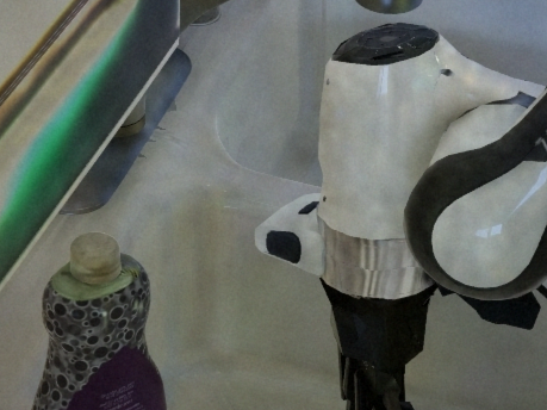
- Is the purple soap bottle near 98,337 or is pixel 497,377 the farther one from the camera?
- pixel 497,377
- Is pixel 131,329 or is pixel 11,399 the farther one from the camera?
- pixel 11,399
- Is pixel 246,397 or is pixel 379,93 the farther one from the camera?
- pixel 246,397
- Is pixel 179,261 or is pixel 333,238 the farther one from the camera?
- pixel 179,261
